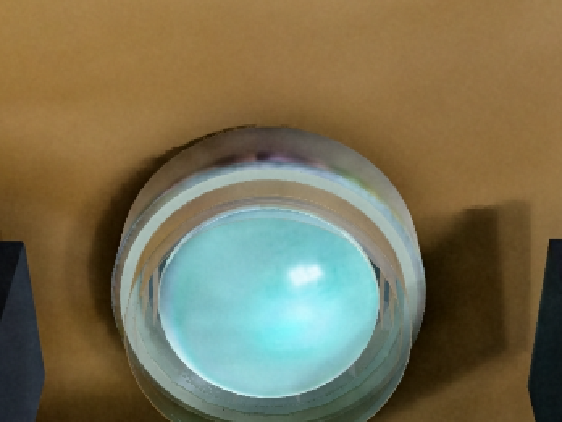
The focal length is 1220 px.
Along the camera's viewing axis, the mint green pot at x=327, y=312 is 15 cm out.
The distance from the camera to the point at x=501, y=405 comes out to 17 cm.
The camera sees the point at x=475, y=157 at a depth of 16 cm.
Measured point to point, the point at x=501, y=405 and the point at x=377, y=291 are 3 cm apart.
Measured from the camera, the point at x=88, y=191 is 16 cm away.
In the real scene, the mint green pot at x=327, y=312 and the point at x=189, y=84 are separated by 3 cm, point to point.
